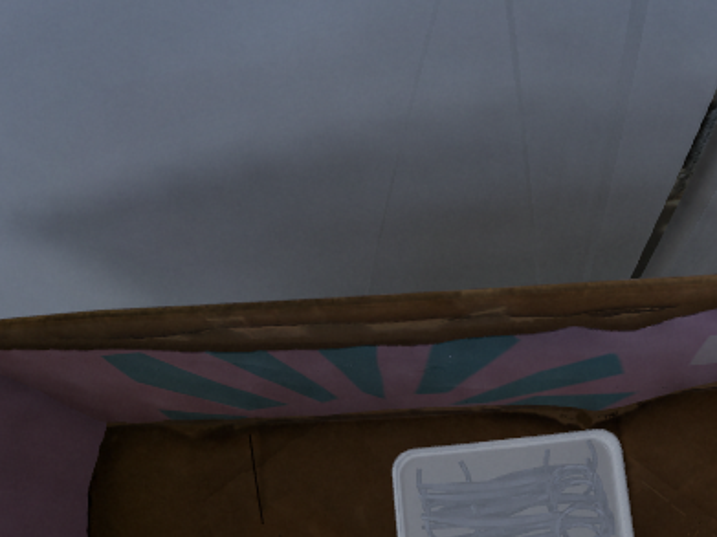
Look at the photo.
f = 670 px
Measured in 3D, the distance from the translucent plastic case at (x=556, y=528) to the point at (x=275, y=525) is 106 millimetres.
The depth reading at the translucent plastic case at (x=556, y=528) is 203 millimetres.
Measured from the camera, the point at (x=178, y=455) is 259 millimetres away.
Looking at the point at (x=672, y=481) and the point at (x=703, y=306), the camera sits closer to the point at (x=703, y=306).
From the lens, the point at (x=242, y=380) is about 204 millimetres away.
